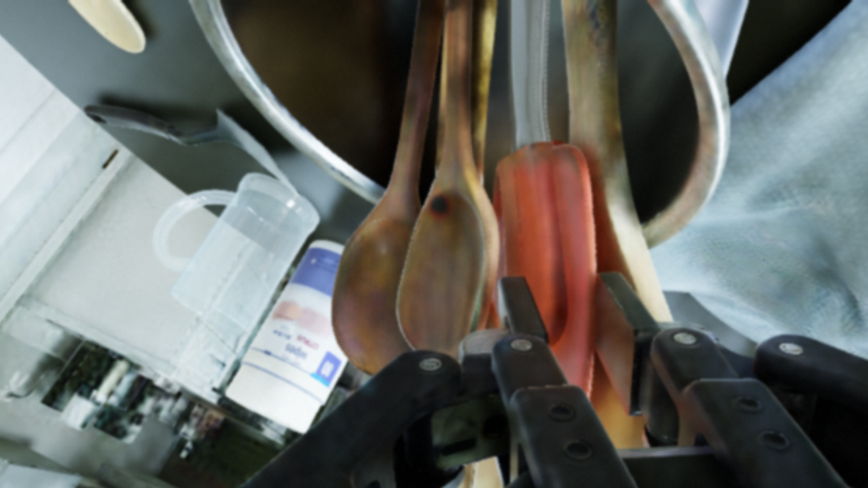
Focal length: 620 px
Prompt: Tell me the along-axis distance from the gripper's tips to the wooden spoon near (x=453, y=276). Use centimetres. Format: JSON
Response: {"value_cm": 4}

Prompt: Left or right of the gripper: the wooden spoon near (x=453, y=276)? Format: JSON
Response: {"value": "left"}

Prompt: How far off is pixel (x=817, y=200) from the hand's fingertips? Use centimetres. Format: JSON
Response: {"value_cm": 23}

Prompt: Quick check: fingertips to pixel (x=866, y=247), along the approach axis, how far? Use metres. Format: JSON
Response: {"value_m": 0.15}

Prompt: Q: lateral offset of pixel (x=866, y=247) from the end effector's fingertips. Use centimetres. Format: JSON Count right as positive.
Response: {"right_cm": 20}

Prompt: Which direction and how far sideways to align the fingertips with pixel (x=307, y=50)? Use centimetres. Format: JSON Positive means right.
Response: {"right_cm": -8}

